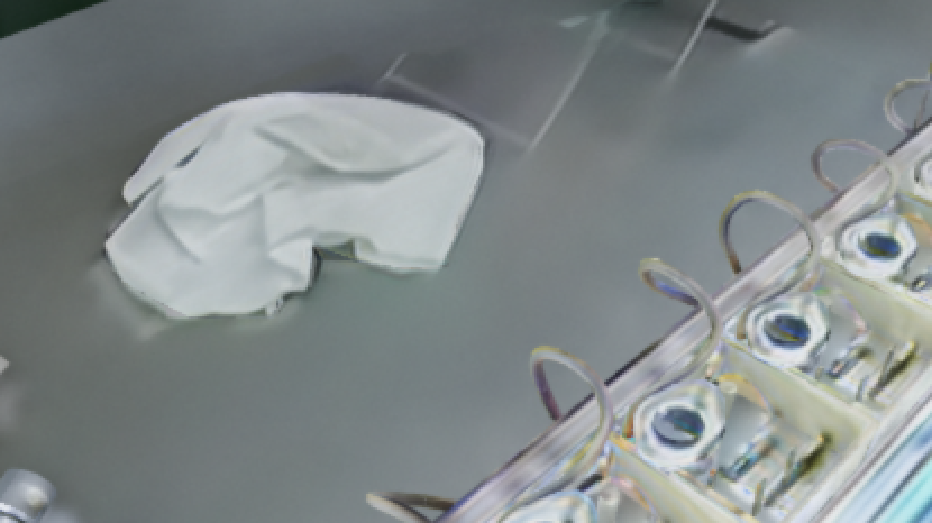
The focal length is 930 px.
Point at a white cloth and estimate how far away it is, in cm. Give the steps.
Location: (270, 194)
Edges: (128, 205), (466, 205)
Span in pixels = 466 - 128 = 338 px
Physical span ≈ 20.2 cm
Distance = focal length * physical span / span in pixels = 930 * 20.2 / 338 = 55.6 cm
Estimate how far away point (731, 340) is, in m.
0.265
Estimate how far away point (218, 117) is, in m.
0.572
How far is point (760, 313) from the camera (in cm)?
26.4
